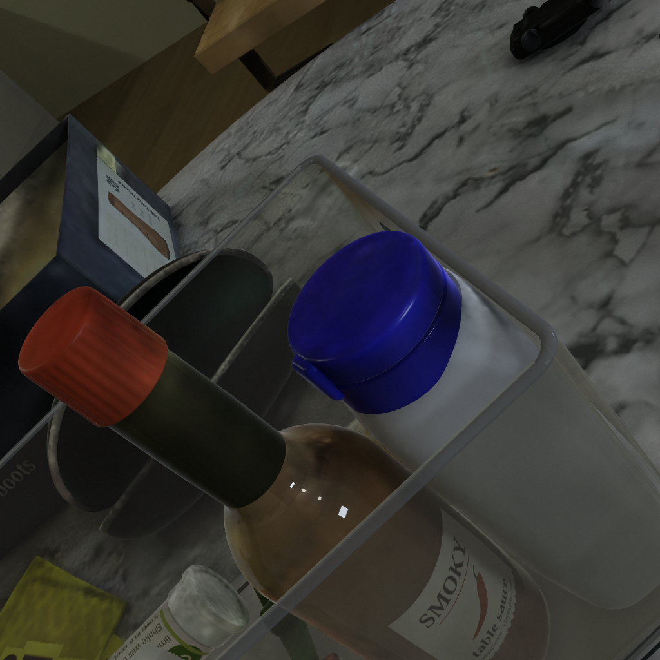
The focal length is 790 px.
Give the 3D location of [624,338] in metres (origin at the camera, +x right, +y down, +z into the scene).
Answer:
(0.113, 0.003, 0.302)

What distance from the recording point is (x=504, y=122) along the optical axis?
17.36 inches

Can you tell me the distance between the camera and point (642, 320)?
302 millimetres

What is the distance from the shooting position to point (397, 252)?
17.6 centimetres

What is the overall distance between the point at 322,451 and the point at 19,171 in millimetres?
548

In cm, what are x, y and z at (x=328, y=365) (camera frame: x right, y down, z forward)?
(0.0, 0.8, 17.0)

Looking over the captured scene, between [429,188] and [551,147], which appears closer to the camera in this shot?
[551,147]

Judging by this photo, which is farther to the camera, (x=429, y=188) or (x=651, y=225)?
(x=429, y=188)

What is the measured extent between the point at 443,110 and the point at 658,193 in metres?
0.189

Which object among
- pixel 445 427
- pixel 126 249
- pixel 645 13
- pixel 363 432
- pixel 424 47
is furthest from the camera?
pixel 424 47

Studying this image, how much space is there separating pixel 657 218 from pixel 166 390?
0.794 feet

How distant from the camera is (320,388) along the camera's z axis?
177mm

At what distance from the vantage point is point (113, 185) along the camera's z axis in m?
0.584

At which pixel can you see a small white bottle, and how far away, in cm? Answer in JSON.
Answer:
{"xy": [188, 617], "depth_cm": 31.2}

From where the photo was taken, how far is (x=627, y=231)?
1.097 ft

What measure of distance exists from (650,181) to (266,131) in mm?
381

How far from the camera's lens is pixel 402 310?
164 mm

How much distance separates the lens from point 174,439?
0.171 metres
